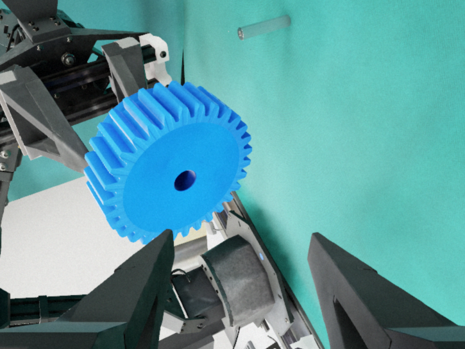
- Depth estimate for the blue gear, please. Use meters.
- about 0.223 m
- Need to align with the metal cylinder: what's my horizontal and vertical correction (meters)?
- right by 0.024 m, then up by 0.061 m
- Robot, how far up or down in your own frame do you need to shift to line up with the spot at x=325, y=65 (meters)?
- up by 0.032 m
